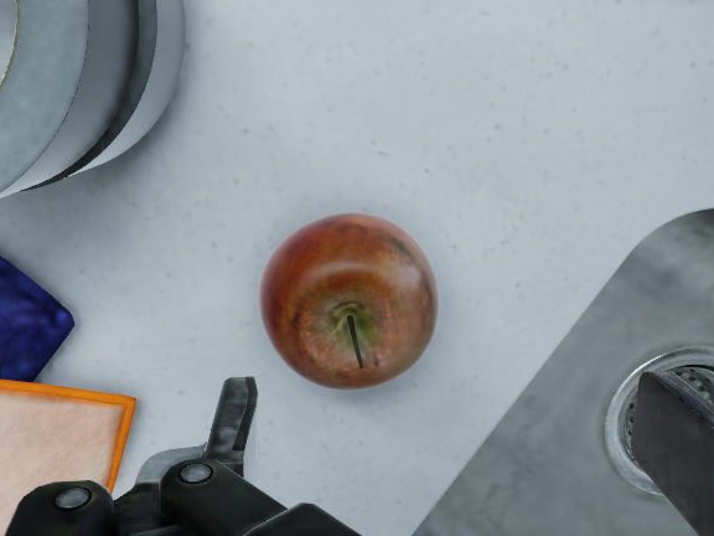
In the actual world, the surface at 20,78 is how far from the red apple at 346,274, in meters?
Close to 0.114 meters.
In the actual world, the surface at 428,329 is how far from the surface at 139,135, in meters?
Close to 0.129 meters.
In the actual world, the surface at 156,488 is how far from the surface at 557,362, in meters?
Close to 0.394 meters.
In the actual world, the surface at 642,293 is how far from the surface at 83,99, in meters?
Close to 0.386 meters.
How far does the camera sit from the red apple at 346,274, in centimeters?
23.4 centimeters from the camera.
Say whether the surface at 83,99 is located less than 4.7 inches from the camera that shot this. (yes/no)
No
